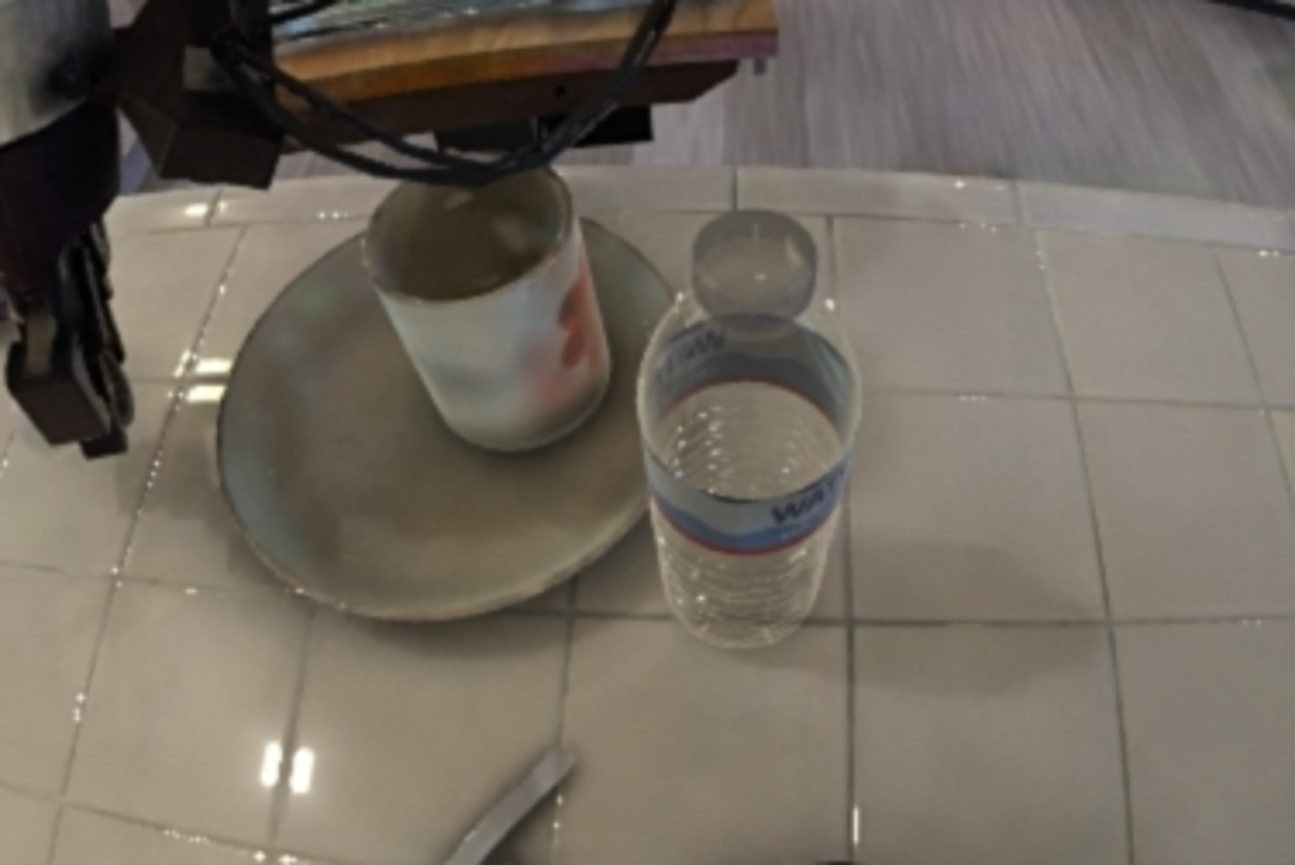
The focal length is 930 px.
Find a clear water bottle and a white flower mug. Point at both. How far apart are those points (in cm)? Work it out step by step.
Clear water bottle: pixel (718, 398), depth ≈ 22.4 cm
White flower mug: pixel (483, 308), depth ≈ 32.0 cm
Difference across the image ≈ 8.6 cm
Depth difference = 32.0 − 22.4 = 9.6 cm
Straight-line distance = √(difference across the image² + depth difference²) = √(8.6² + 9.6²) = 12.9 cm
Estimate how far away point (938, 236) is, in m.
0.467
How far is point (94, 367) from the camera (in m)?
0.326
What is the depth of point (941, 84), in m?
1.920
